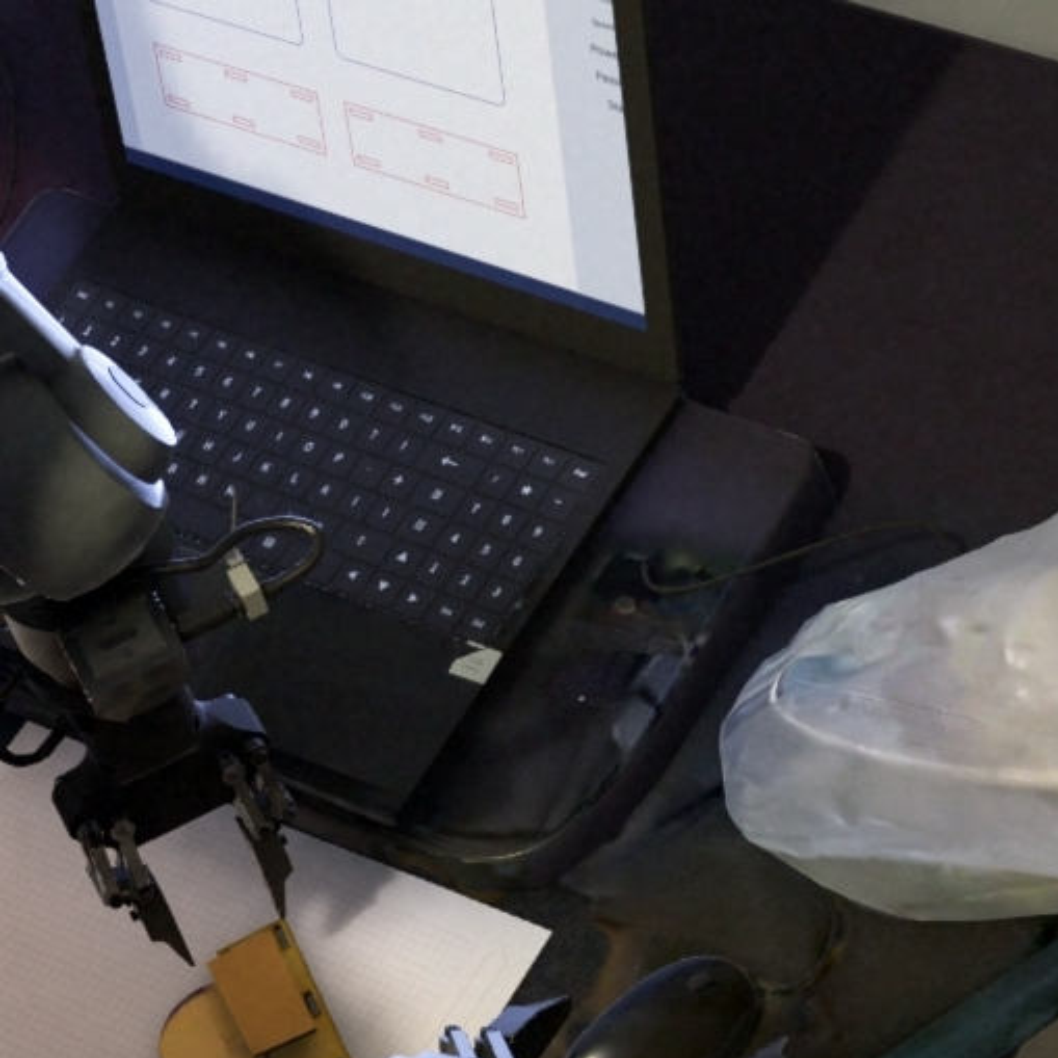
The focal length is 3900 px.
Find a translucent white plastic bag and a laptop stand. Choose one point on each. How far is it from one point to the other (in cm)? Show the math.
Translucent white plastic bag: at (890, 718), depth: about 169.5 cm
Laptop stand: at (535, 757), depth: about 178.2 cm
Gap in the image plane: about 15.8 cm
Depth gap = 178.2 - 169.5 = 8.7 cm
Distance = sqrt(gap in the image plane^2 + depth gap^2) = sqrt(15.8^2 + 8.7^2) = 18.0 cm
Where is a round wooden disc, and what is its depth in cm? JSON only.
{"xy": [181, 1048], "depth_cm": 175.2}
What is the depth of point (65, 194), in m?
2.057
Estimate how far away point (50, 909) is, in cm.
182.2
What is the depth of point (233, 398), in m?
1.933
